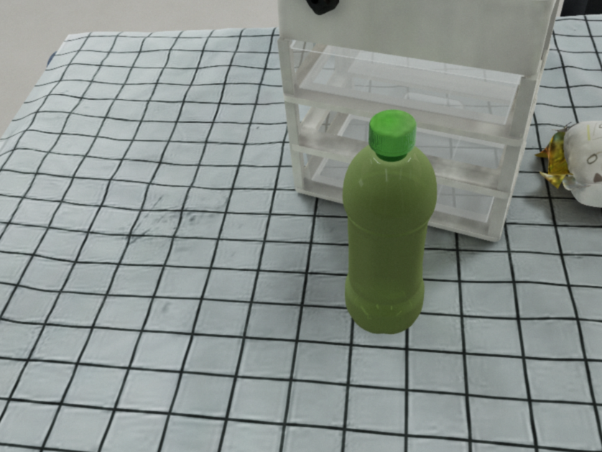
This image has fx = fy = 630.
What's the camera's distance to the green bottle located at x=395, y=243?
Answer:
457 mm
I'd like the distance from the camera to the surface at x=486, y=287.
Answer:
575 mm
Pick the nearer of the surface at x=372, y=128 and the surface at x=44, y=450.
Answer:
the surface at x=372, y=128
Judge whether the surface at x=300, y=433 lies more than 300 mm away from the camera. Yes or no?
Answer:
yes
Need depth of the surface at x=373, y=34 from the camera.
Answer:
507 mm
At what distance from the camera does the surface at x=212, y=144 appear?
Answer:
745 mm
